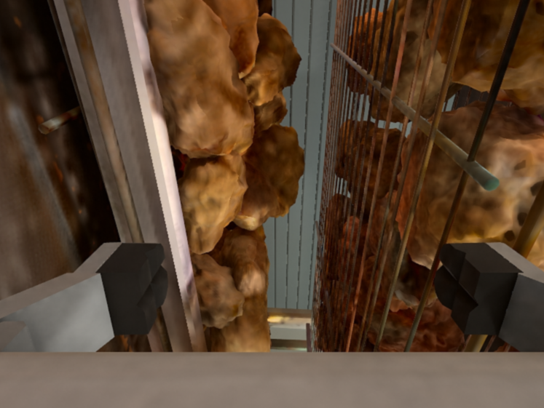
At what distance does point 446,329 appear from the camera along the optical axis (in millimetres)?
233

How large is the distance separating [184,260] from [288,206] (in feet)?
0.301

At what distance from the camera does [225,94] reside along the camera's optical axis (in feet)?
0.388

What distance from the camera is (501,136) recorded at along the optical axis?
122 millimetres

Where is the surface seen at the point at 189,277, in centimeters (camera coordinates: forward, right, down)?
(14.6, -3.6, 3.2)

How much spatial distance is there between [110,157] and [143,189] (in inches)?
0.77

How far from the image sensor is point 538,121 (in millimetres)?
137

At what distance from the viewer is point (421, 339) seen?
0.240 metres

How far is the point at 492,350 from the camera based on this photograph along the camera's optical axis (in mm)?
455

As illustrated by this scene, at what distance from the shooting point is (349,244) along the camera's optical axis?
0.281 metres

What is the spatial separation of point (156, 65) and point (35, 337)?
0.082 meters

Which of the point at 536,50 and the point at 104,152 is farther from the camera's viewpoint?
the point at 104,152

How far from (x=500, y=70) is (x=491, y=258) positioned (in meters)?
0.050

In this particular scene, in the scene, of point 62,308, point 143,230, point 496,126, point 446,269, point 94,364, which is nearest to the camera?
point 94,364

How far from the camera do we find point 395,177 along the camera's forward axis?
17.6cm

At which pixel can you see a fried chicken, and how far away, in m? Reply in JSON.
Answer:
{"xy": [187, 57], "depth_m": 0.104}

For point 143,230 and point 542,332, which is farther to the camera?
point 143,230

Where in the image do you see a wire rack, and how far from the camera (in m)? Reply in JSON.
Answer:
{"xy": [481, 172], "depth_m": 0.095}

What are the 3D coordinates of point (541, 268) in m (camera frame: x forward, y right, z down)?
(0.130, 0.107, 0.026)
